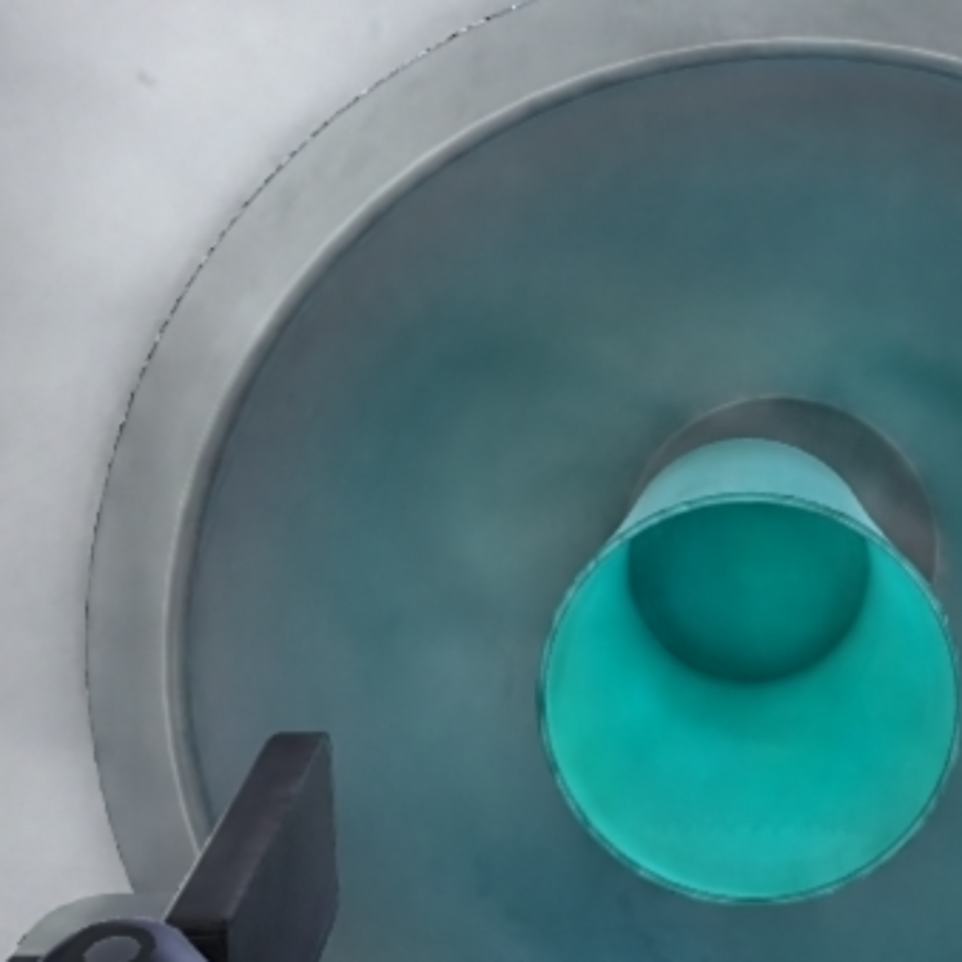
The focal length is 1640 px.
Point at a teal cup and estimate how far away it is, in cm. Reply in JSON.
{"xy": [767, 767], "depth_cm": 22.2}
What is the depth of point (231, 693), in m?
0.20
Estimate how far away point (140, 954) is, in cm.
12.9
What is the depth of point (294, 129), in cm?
18.5
